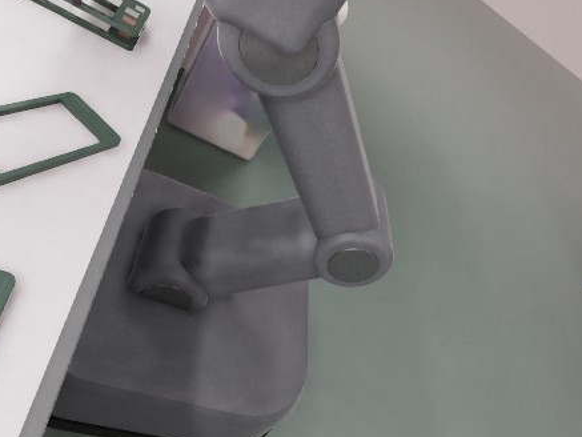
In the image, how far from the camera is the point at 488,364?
6.213ft

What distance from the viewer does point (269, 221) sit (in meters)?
0.990

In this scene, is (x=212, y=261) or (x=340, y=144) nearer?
(x=340, y=144)

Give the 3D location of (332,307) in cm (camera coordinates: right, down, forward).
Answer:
(13.9, 29.8, 165.7)

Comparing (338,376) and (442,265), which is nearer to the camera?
(338,376)

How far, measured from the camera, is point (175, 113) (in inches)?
70.23

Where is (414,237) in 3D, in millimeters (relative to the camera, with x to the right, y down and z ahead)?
(559, 87, 2200)

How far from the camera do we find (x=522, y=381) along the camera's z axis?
6.362 feet

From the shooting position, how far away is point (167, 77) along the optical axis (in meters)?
0.681

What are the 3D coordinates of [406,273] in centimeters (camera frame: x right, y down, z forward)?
(47.5, 22.7, 199.6)

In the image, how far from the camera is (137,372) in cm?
91.5

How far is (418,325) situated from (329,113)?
1.310 meters

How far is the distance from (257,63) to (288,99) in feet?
0.236

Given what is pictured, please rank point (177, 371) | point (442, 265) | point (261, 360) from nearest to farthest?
point (177, 371), point (261, 360), point (442, 265)

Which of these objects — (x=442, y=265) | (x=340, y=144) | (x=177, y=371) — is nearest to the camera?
(x=340, y=144)

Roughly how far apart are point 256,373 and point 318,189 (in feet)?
1.436

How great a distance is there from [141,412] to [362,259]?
1.632 ft

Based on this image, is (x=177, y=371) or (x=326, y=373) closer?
(x=177, y=371)

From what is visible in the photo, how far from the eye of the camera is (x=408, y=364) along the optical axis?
1.666m

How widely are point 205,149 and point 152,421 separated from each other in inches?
42.34

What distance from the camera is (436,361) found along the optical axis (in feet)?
5.734

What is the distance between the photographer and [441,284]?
81.77 inches

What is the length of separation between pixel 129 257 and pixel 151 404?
0.295 metres
